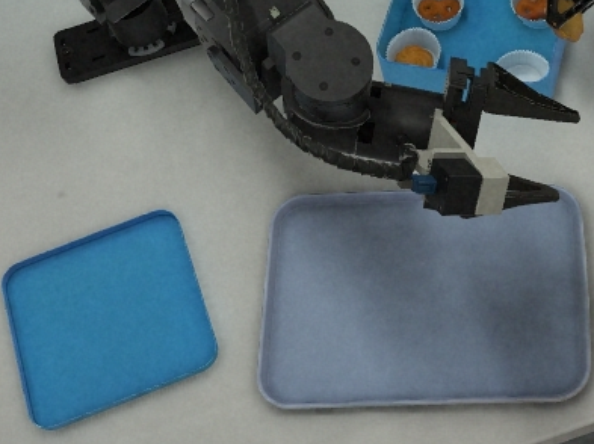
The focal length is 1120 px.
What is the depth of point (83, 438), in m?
1.045
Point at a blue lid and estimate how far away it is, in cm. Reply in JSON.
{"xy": [112, 352], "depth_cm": 108.3}
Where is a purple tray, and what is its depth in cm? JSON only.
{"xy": [482, 328], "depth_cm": 106.1}
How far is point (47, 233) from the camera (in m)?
1.152
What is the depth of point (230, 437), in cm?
103.4
